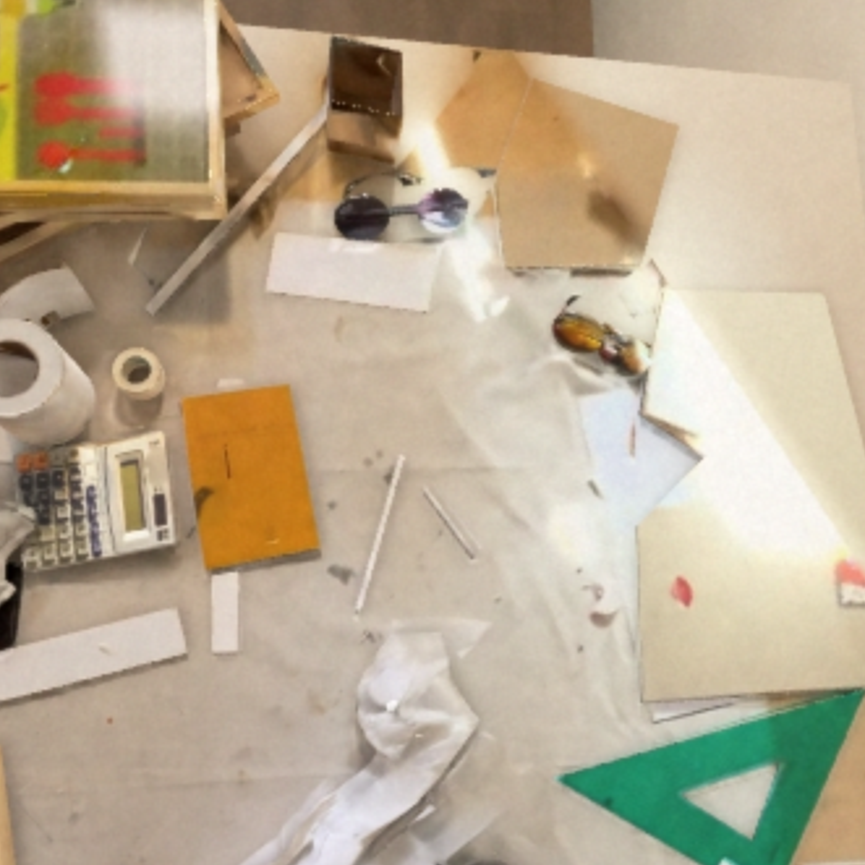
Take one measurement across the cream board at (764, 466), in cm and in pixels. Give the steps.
Physical size ≈ 41.8 cm
Endpoints: (764, 293), (764, 695)
Size in the image = 695 - 293 = 402 px
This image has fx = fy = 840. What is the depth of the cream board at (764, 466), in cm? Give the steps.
Distance from the camera = focal length · physical size / size in the image = 840 · 41.8 / 402 = 87.3 cm
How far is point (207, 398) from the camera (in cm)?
78.8
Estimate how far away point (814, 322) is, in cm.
90.3
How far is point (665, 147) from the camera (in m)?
0.918
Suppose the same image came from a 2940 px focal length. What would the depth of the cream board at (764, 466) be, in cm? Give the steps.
Distance from the camera = focal length · physical size / size in the image = 2940 · 41.8 / 402 = 305.7 cm
